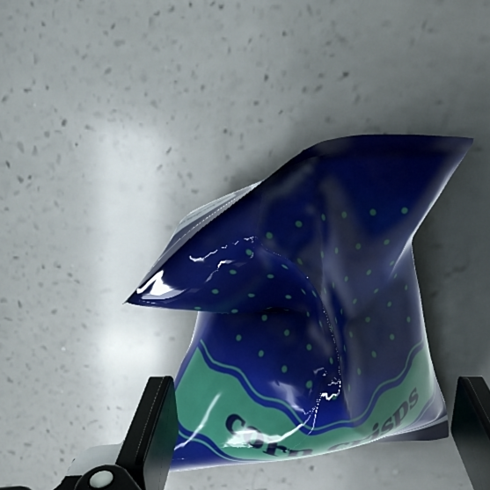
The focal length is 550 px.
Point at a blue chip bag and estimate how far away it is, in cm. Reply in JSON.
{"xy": [310, 263], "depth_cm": 17.5}
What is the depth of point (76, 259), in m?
0.24
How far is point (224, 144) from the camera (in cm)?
23.4
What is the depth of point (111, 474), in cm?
12.2
